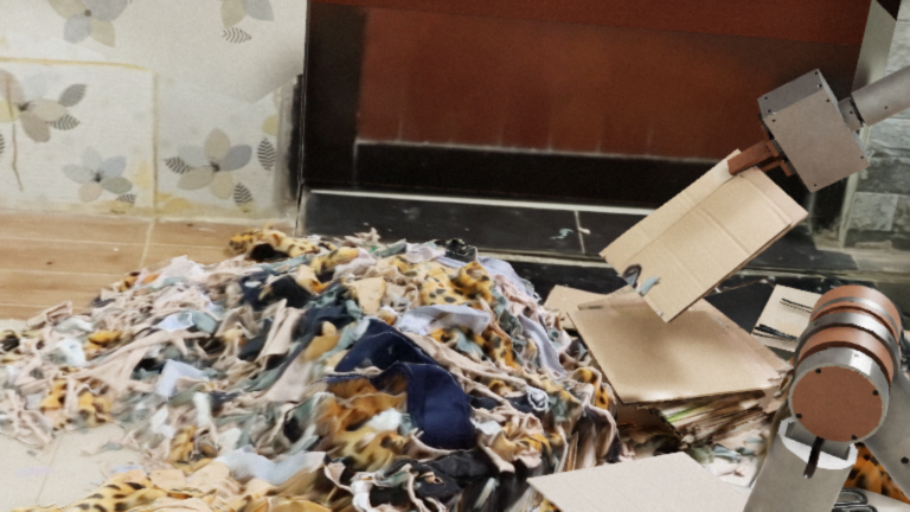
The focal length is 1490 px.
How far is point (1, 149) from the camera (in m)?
2.24
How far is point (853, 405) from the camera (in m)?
0.86
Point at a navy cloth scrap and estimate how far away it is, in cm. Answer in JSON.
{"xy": [435, 385], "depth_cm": 166.6}
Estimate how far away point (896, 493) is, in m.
1.79
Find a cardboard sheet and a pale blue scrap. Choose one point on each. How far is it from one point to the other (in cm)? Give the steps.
Cardboard sheet: pixel (731, 219), depth: about 185.9 cm
Pale blue scrap: pixel (177, 379), depth: about 179.1 cm
Difference in the image plane: about 70.6 cm
Depth difference = 185.9 - 179.1 = 6.8 cm
Total distance = sqrt(difference in the image plane^2 + depth difference^2) = sqrt(70.6^2 + 6.8^2) = 70.9 cm
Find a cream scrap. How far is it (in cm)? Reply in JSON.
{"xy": [282, 325], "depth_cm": 178.8}
